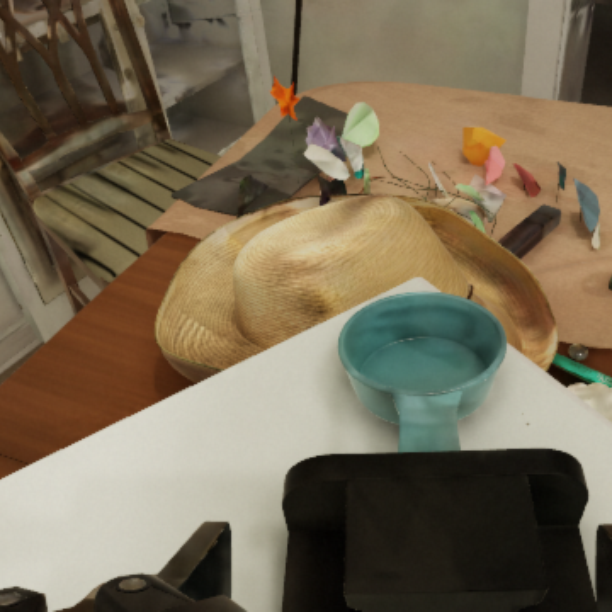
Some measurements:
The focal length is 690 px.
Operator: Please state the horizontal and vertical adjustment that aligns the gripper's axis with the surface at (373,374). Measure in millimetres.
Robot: 11 left / 31 up
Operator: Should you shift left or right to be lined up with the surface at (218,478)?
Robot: left
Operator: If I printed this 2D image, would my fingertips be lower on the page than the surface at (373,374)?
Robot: yes
